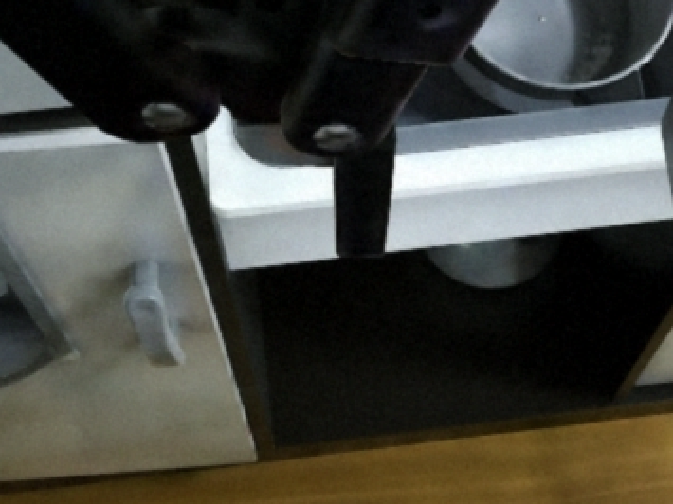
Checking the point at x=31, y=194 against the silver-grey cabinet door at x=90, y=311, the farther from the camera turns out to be the silver-grey cabinet door at x=90, y=311.
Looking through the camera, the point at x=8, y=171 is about 480 mm away.
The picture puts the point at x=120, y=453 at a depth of 874 mm.
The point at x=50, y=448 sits 847 mm from the camera.
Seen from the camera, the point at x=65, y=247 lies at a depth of 549 mm.
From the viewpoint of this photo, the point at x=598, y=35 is 639 mm away.
